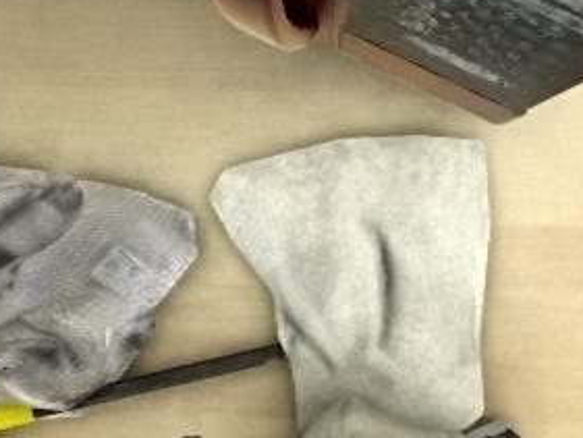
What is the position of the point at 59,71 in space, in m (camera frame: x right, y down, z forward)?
(-0.154, -0.100, 0.392)

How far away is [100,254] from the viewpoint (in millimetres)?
356

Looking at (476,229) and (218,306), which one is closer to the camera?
(476,229)

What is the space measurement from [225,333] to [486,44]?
0.822ft

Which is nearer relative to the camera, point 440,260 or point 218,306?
point 440,260

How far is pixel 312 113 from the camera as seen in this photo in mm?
380

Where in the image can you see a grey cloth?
(81, 266)

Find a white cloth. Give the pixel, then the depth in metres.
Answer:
[393,418], 0.349 metres

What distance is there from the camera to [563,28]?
18.7 centimetres

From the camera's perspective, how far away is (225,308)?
1.281 feet

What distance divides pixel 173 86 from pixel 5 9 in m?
0.12

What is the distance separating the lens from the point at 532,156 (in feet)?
1.22

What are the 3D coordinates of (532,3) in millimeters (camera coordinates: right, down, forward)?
(80, -72, 180)

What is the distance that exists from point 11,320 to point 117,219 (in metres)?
0.08

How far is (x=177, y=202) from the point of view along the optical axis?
390 millimetres

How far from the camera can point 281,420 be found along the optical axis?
1.282 feet

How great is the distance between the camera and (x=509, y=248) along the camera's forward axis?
374 millimetres

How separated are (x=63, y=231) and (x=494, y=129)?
0.962ft
